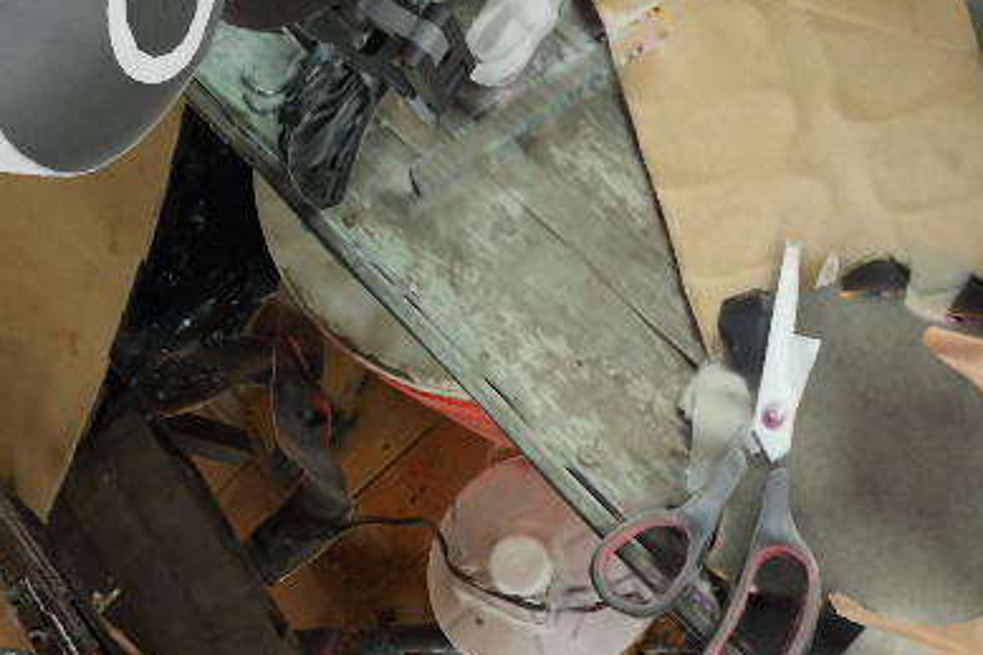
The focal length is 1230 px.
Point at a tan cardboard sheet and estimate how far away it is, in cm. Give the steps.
Pixel: (825, 140)
Endpoints: (649, 171), (982, 64)
Size in the image = √((982 − 649)² + (171 − 64)²) = 350 px
Physical size ≈ 13.8 cm
Distance from the camera = focal length × physical size / size in the image = 1230 × 13.8 / 350 = 48.5 cm
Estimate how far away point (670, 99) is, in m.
0.534
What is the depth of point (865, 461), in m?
0.478
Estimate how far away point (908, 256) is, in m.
0.492
